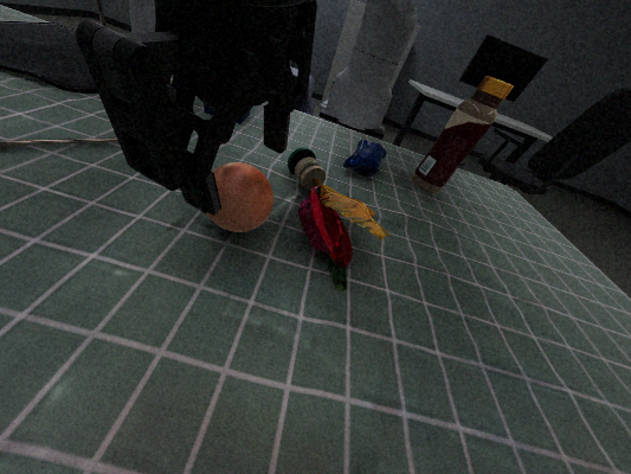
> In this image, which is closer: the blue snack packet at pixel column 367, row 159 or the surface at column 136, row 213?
surface at column 136, row 213
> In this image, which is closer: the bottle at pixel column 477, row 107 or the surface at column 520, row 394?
surface at column 520, row 394
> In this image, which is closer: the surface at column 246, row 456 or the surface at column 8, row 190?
surface at column 246, row 456
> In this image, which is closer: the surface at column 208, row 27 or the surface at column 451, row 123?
surface at column 208, row 27
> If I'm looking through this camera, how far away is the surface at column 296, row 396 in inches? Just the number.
5.4
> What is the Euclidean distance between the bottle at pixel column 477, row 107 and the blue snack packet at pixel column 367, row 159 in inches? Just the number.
6.3
